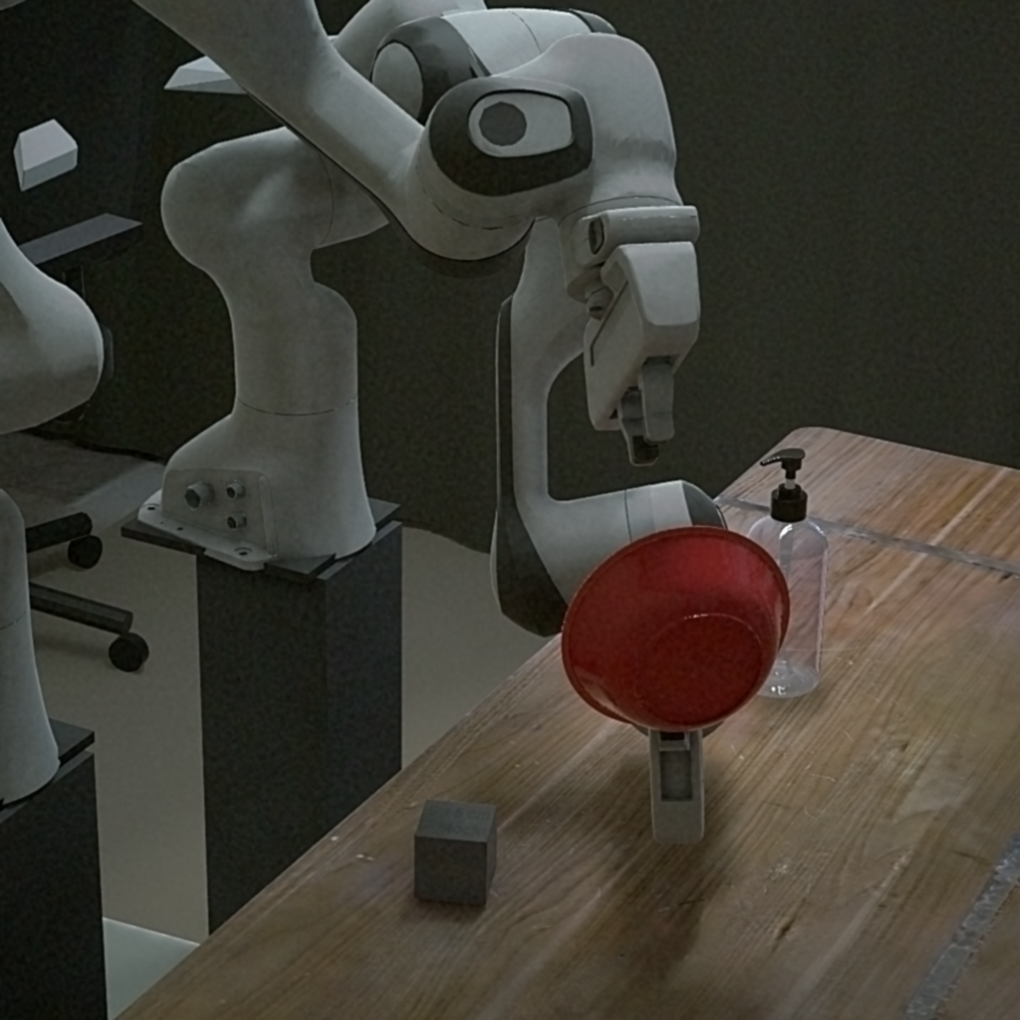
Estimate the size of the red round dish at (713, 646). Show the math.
Actual size ~ 14.3 cm
Edges: (642, 726), (708, 525)
Size in pixels = sqrt((708 - 642)**2 + (726 - 525)**2) = 212 px
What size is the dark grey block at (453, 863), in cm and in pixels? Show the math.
Actual size ~ 7.4 cm
Edges: (450, 901), (459, 801)
Size in pixels = sqrt((459 - 450)**2 + (901 - 801)**2) = 100 px
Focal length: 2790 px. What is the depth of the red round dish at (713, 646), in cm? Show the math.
Distance from the camera = focal length * actual size / size in pixels = 2790 * 14.3 / 212 = 188.2 cm
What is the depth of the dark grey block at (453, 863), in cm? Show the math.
Distance from the camera = focal length * actual size / size in pixels = 2790 * 7.4 / 100 = 206.5 cm
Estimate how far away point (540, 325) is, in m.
2.105
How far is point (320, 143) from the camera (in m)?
1.987
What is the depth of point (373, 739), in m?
2.678
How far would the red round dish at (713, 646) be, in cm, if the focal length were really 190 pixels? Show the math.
Distance from the camera = focal length * actual size / size in pixels = 190 * 14.3 / 212 = 12.8 cm
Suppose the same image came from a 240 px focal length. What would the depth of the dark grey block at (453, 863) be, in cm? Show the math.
Distance from the camera = focal length * actual size / size in pixels = 240 * 7.4 / 100 = 17.8 cm
